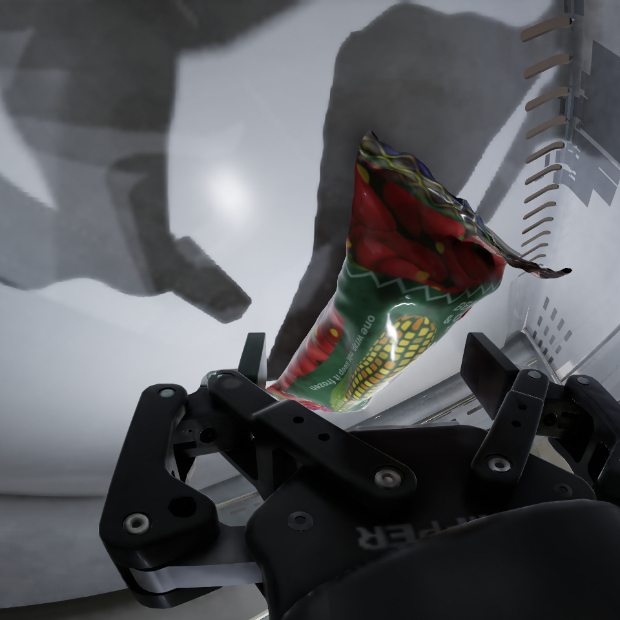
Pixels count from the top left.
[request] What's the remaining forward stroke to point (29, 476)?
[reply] 42 mm
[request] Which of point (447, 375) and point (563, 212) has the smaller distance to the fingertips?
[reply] Point (563, 212)
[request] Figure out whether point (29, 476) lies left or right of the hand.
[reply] Left
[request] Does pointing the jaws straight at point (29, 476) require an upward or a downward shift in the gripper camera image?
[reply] Down
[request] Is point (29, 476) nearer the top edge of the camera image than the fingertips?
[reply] No
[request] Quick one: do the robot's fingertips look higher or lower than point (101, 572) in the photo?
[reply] Higher
